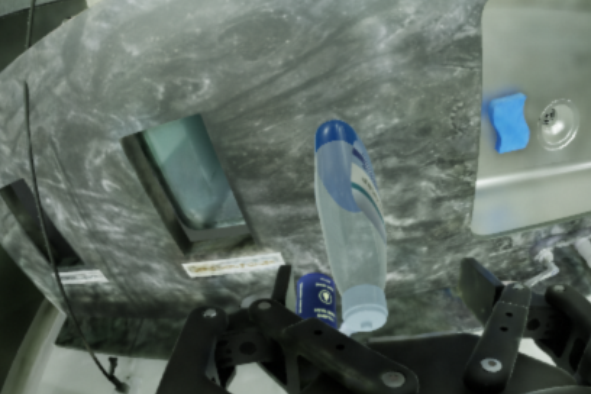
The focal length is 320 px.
what's the forward distance to the clear bottle at column 364, row 302 from the fingertips along the approach axis
Answer in centimetres.
Along the tool axis, the clear bottle at column 364, row 302 sits beyond the tool tip by 3.1 cm.
Do you know how far the fingertips are from the spot at column 380, row 42, in centimetres?
The separation between the fingertips and the spot at column 380, row 42 measures 25.7 cm.
How much should the end effector move right or left, up or down, and forward or back to get to the spot at column 112, row 52, in centimetres?
To touch the spot at column 112, row 52, the robot must shift its gripper 28.2 cm left, 18.2 cm up and 18.4 cm forward.
In image space from the wrist cam, does the gripper go up or down toward the clear bottle at column 364, row 302?
Judging by the wrist camera, the tool tip reaches alignment with the clear bottle at column 364, row 302 by moving down.
In the approach direction, what's the distance between the fingertips and the spot at column 199, row 44, in centimetres?
Counting only the direction the gripper points, the spot at column 199, row 44 is ahead of the jaw tips by 18.7 cm.
Sideways adjustment for the spot at column 199, row 44, in centimetres?
The TCP must translate sideways to align with the spot at column 199, row 44, by 16.4 cm left.
In the wrist cam, what up/down offset separates the end effector's pointing axis from the spot at column 199, row 44, in centimetres?
Viewed through the wrist-mounted camera, the spot at column 199, row 44 is displaced vertically from the gripper's boresight by 17.5 cm up.
